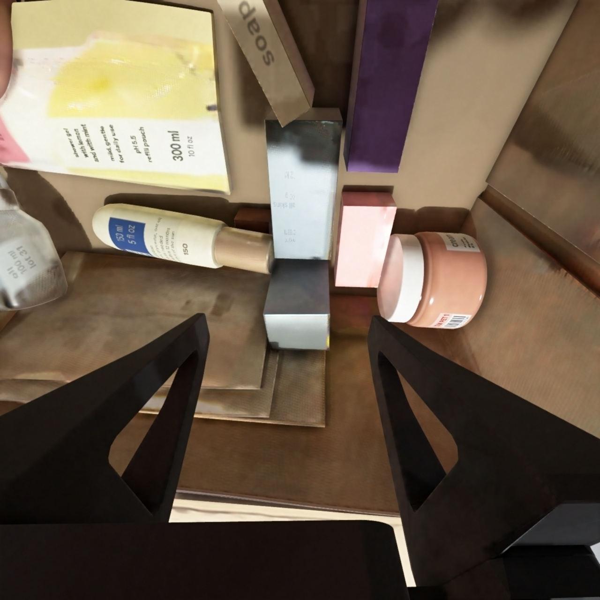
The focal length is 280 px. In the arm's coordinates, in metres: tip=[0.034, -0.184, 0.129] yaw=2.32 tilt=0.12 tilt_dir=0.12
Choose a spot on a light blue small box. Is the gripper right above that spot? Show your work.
Light blue small box: at (314, 152)
Going straight down, the gripper lands at: (304, 197)
Error right in the image ≈ 0.007 m
Error up in the image ≈ 0.032 m
Image right, in the arm's axes = (cos(yaw), sin(yaw)) = (cos(2.32), sin(2.32)) = (-0.681, 0.732)
Image up, in the arm's axes = (-sin(yaw), cos(yaw)) = (-0.732, -0.681)
Move = error right * image right + error up * image up = 0.007 * (-0.681, 0.732) + 0.032 * (-0.732, -0.681) = (-0.028, -0.017) m
New position = tip + move = (0.034, -0.184) + (-0.028, -0.017) = (0.006, -0.201) m
Distance to move = sqrt((-0.028)^2 + (-0.017)^2) = 0.033 m
Lined up (within 0.02 m)? 0.033 >= 0.02, so no
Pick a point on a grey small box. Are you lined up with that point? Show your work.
Grey small box: at (306, 330)
Going straight down, the gripper lands at: (304, 197)
Error right in the image ≈ 0.009 m
Error up in the image ≈ -0.086 m
Image right, in the arm's axes = (cos(yaw), sin(yaw)) = (cos(2.32), sin(2.32)) = (-0.681, 0.732)
Image up, in the arm's axes = (-sin(yaw), cos(yaw)) = (-0.732, -0.681)
Move = error right * image right + error up * image up = 0.009 * (-0.681, 0.732) + (-0.086) * (-0.732, -0.681) = (0.057, 0.065) m
New position = tip + move = (0.034, -0.184) + (0.057, 0.065) = (0.091, -0.119) m
Distance to move = sqrt(0.057^2 + 0.065^2) = 0.086 m
Lined up (within 0.02 m)? 0.086 >= 0.02, so no
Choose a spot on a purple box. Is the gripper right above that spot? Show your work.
Purple box: at (373, 122)
Going straight down, the gripper lands at: (304, 197)
Error right in the image ≈ 0.043 m
Error up in the image ≈ 0.051 m
Image right, in the arm's axes = (cos(yaw), sin(yaw)) = (cos(2.32), sin(2.32)) = (-0.681, 0.732)
Image up, in the arm's axes = (-sin(yaw), cos(yaw)) = (-0.732, -0.681)
Move = error right * image right + error up * image up = 0.043 * (-0.681, 0.732) + 0.051 * (-0.732, -0.681) = (-0.067, -0.003) m
New position = tip + move = (0.034, -0.184) + (-0.067, -0.003) = (-0.033, -0.187) m
Distance to move = sqrt((-0.067)^2 + (-0.003)^2) = 0.067 m
Lined up (within 0.02 m)? 0.067 >= 0.02, so no
